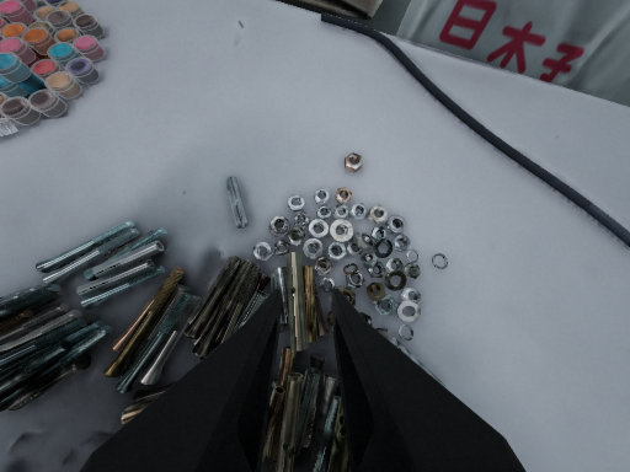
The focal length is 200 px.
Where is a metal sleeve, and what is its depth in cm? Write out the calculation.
Position in the image: (299, 311)
Endpoints: (294, 252), (299, 350)
Span in the image = sqrt((299 - 294)^2 + (350 - 252)^2) = 98 px
Physical span: about 6.4 cm
Distance from the camera = focal length * physical span / span in the image = 200 * 6.4 / 98 = 13.1 cm
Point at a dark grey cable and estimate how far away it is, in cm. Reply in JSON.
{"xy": [516, 157], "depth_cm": 19.5}
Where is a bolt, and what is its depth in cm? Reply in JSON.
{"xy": [30, 347], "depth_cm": 12.6}
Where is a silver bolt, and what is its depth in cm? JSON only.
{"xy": [48, 279], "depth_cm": 14.7}
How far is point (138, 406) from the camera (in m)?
0.123
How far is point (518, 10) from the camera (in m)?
0.201
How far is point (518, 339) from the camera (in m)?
0.154
